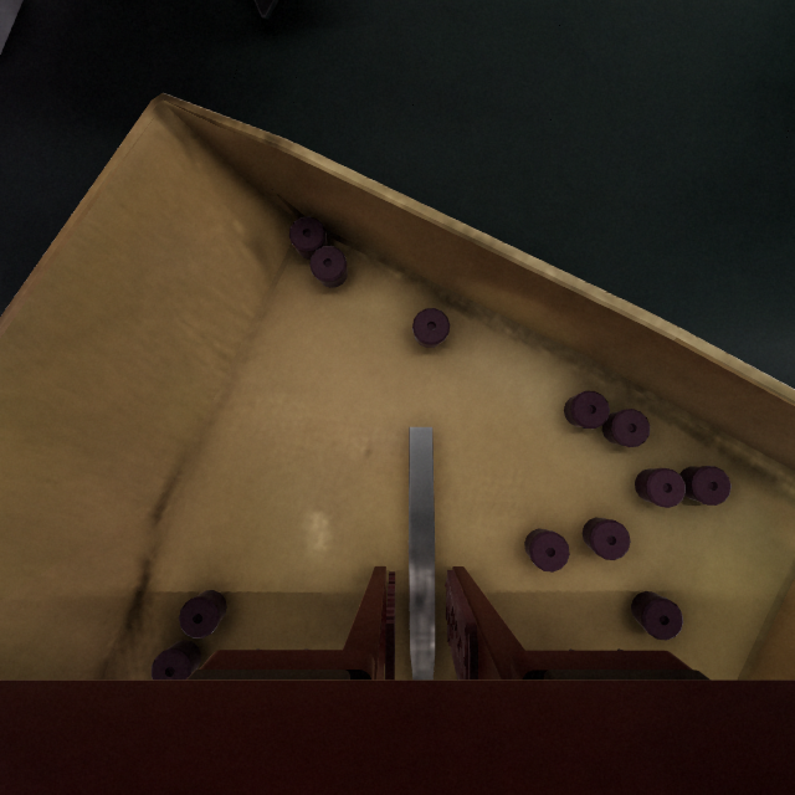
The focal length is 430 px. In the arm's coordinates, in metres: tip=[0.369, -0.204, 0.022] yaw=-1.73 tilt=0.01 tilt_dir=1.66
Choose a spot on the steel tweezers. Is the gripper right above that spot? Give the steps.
Steel tweezers: at (422, 534)
Spot straight below the gripper: (418, 595)
Error right in the image ≈ 0.002 m
Error up in the image ≈ 0.020 m
Image right, in the arm's axes = (cos(yaw), sin(yaw)) = (cos(-1.73), sin(-1.73)) = (-0.159, -0.987)
Image up, in the arm's axes = (-sin(yaw), cos(yaw)) = (0.987, -0.159)
Move = error right × image right + error up × image up = 0.002 × (-0.159, -0.987) + 0.020 × (0.987, -0.159) = (0.019, -0.005) m
Goal = tip + move = (0.369, -0.204) + (0.019, -0.005) = (0.388, -0.209) m
Distance to move = √(0.019² + (-0.005)²) = 0.01965 m
Lined up (within 0.02 m)? 0.01965 < 0.02, so yes
